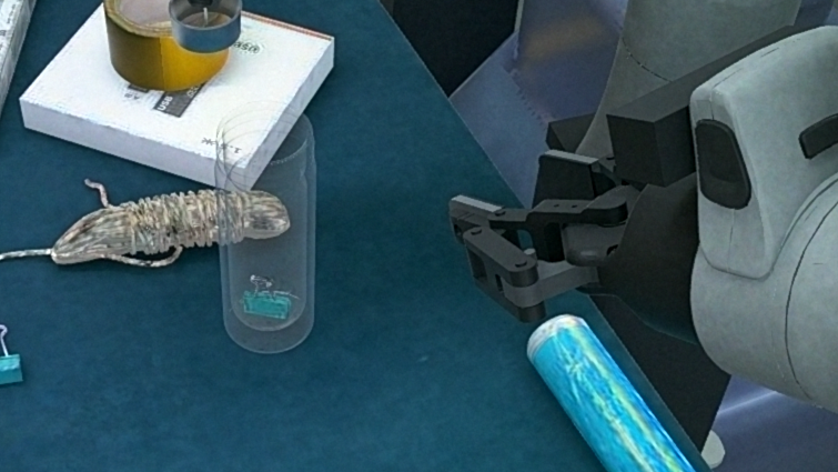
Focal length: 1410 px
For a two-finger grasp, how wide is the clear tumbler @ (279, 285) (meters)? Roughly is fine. 0.07 metres
